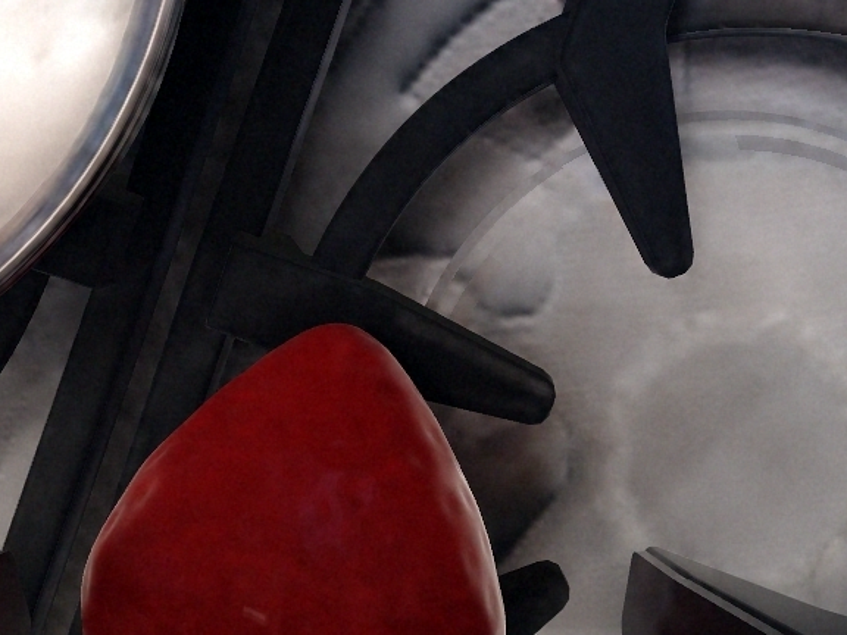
With respect to the gripper tips, the lateral displacement of pixel (743, 413) is 2 inches right.
From the end effector fingertips to pixel (560, 282) it is 2 inches.
The depth of pixel (743, 413) is 6 inches.
